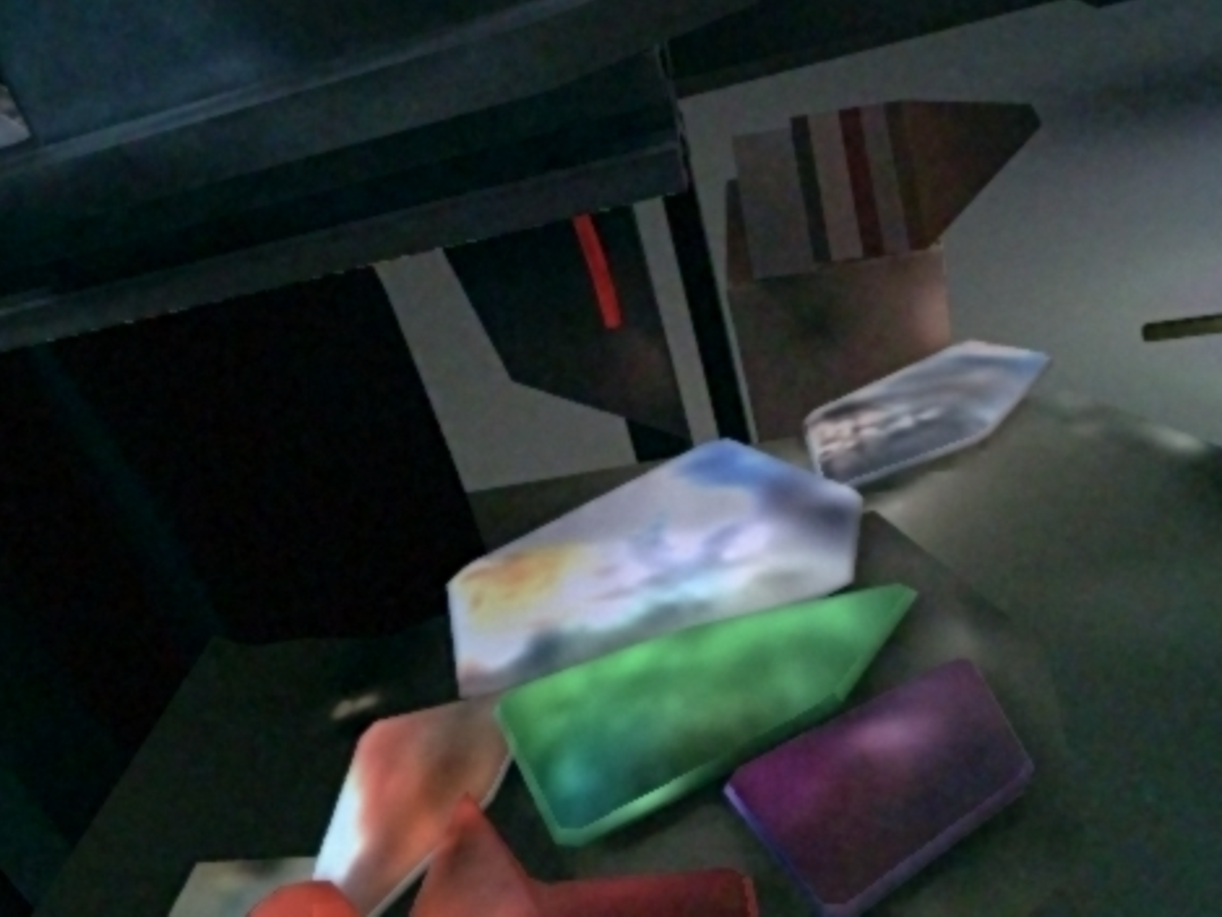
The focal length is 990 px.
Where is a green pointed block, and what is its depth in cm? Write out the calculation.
Pixel: (809, 657)
Opposite edges: (523, 780), (916, 593)
Apparent size = √((916 − 523)² + (780 − 593)²) = 435 px
Physical size ≈ 10.8 cm
Distance from the camera = focal length × physical size / apparent size = 990 × 10.8 / 435 = 24.6 cm
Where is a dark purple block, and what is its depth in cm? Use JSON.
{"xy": [884, 806], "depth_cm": 19.1}
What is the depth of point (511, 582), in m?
0.30
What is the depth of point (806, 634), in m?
0.24
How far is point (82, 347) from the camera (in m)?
0.44
